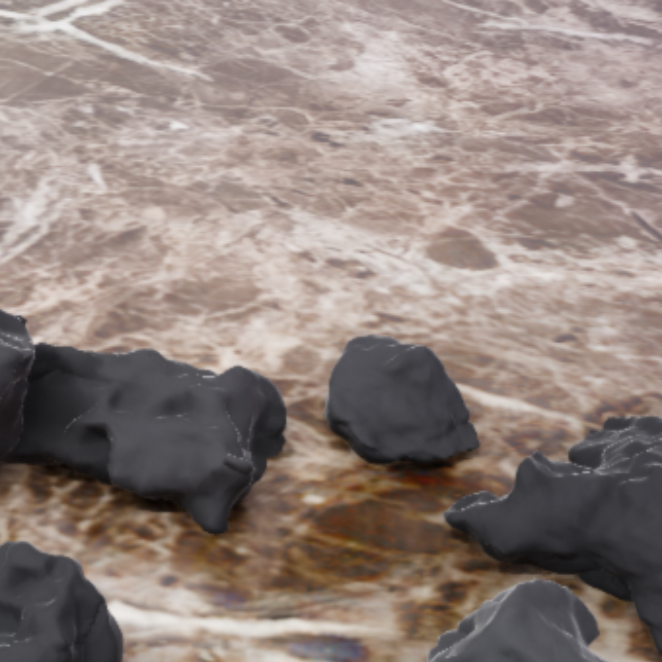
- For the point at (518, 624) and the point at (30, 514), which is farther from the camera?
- the point at (30, 514)
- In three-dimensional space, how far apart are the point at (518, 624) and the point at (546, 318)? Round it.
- 13 cm
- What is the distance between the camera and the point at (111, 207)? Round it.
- 40 cm
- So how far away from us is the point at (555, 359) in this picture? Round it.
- 37 cm
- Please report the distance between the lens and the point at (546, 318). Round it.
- 38 cm
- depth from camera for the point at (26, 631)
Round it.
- 26 cm
